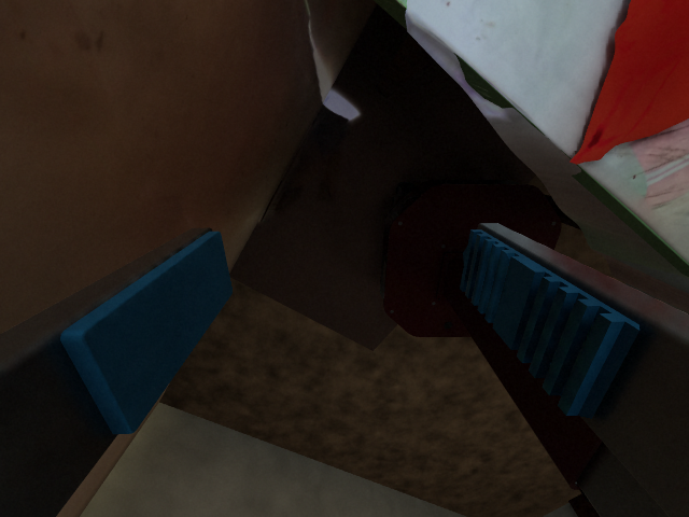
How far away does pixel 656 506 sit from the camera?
285 millimetres

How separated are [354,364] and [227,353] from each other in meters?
0.678

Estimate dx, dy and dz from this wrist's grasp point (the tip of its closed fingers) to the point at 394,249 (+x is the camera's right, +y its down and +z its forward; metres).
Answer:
(0.152, -0.029, 0.722)

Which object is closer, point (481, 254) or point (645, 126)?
point (481, 254)

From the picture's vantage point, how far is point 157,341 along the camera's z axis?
5.0cm

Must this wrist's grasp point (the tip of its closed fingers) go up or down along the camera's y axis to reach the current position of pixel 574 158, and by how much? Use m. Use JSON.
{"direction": "up", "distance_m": 0.090}

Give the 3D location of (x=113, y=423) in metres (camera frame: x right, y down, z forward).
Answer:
(-0.037, 0.027, 0.043)

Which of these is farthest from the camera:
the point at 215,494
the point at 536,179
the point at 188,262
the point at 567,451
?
the point at 215,494

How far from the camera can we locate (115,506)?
1.147 m

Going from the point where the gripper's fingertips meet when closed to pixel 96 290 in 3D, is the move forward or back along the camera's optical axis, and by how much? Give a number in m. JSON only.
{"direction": "back", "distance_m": 0.038}

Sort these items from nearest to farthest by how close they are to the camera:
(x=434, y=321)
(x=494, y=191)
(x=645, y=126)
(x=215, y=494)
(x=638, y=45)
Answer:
(x=638, y=45) → (x=645, y=126) → (x=494, y=191) → (x=434, y=321) → (x=215, y=494)

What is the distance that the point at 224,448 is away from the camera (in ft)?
5.068

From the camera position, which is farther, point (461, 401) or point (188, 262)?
point (461, 401)

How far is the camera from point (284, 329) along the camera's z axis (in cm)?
132.7

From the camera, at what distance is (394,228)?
0.778 m

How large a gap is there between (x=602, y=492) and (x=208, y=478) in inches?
67.90

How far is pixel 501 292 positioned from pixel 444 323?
0.939 metres

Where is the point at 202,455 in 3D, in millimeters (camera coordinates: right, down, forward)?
(-786, 1091, 1463)

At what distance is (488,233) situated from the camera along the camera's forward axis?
2.94 inches

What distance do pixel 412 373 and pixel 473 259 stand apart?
1562 mm

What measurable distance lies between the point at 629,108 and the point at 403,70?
1.580ft

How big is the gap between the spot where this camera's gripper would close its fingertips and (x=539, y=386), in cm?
52.7

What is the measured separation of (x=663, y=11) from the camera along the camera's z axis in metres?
0.191

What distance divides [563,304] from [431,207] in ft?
2.469

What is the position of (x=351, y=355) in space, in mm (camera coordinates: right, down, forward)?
(37, 520, 1405)

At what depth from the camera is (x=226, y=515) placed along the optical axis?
1326mm

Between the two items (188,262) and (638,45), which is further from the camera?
(638,45)
